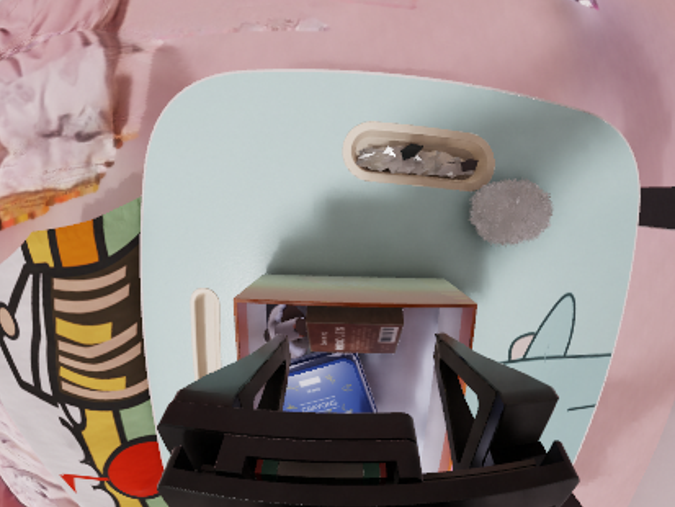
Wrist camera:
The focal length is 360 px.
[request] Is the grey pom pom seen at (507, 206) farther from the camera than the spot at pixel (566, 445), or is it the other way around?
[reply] the spot at pixel (566, 445)
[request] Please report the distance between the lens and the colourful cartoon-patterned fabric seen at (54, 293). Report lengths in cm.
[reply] 21.2cm
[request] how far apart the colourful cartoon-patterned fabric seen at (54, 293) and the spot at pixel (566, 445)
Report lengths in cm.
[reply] 45.8cm
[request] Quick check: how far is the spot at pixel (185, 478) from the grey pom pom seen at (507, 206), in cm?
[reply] 20.5cm
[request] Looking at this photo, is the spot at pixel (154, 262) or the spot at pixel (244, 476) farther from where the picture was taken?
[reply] the spot at pixel (154, 262)
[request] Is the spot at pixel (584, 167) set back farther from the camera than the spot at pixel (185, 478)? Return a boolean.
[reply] true
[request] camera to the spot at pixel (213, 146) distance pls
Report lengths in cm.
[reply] 23.4cm
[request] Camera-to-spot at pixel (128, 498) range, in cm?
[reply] 25.4cm
